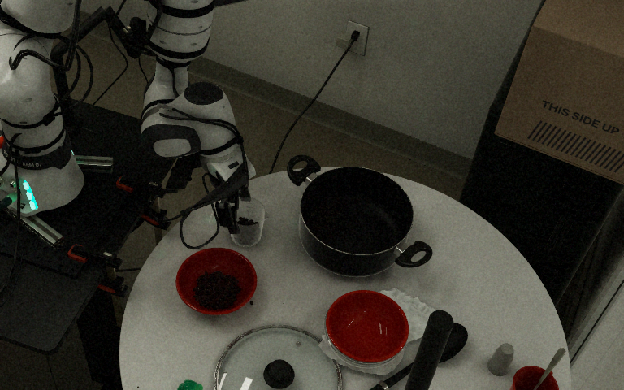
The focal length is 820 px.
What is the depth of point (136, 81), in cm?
312.4
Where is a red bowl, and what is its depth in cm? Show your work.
Location: (240, 269)
Opposite edges: (175, 281), (257, 281)
Size in pixels = 257 - 175 = 82 px
Physical size ≈ 16.5 cm
Distance = focal length × physical size / size in pixels = 820 × 16.5 / 82 = 165.0 cm
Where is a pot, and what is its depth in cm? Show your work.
Location: (378, 197)
Opposite edges: (299, 222), (410, 200)
Size in pixels = √((410 - 299)² + (222 - 200)²) = 113 px
Physical size ≈ 25.5 cm
Distance = focal length × physical size / size in pixels = 820 × 25.5 / 113 = 185.0 cm
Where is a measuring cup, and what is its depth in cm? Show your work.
Location: (249, 232)
Opposite edges: (245, 246), (256, 199)
Size in pixels = √((256 - 245)² + (246 - 199)²) = 48 px
Physical size ≈ 10.7 cm
Distance = focal length × physical size / size in pixels = 820 × 10.7 / 48 = 182.8 cm
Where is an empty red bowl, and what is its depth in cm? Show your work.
Location: (356, 329)
Opposite edges: (326, 326), (408, 326)
Size in pixels = 408 - 326 = 82 px
Physical size ≈ 16.4 cm
Distance = focal length × physical size / size in pixels = 820 × 16.4 / 82 = 164.0 cm
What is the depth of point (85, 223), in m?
1.67
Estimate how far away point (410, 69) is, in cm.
270.4
